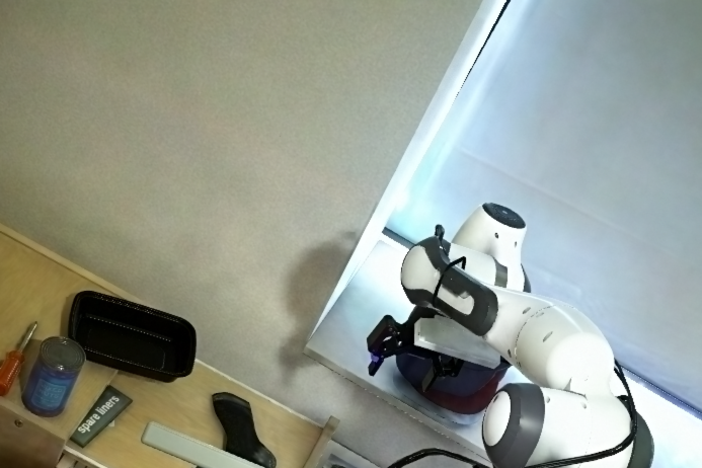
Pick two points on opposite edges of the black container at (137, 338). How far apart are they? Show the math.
Physical size ≈ 22.4 cm
Edges: (69, 319), (195, 356)
Size in the image = sqrt((195 - 69)^2 + (356 - 319)^2) = 131 px
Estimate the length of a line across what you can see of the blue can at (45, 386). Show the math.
Physical size ≈ 7.3 cm
Edges: (27, 378), (69, 397)
Size in the image = sqrt((69 - 27)^2 + (397 - 378)^2) = 46 px
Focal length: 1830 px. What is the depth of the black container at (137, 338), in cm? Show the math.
Distance = focal length * physical size / size in the image = 1830 * 22.4 / 131 = 312.9 cm
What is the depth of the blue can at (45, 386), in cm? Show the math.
Distance = focal length * physical size / size in the image = 1830 * 7.3 / 46 = 290.4 cm
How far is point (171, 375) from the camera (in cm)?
309.4
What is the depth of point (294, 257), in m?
3.21
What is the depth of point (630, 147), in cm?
329.8
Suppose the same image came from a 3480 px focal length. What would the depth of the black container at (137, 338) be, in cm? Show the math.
Distance = focal length * physical size / size in the image = 3480 * 22.4 / 131 = 595.1 cm
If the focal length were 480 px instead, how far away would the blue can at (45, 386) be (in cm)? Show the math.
Distance = focal length * physical size / size in the image = 480 * 7.3 / 46 = 76.2 cm
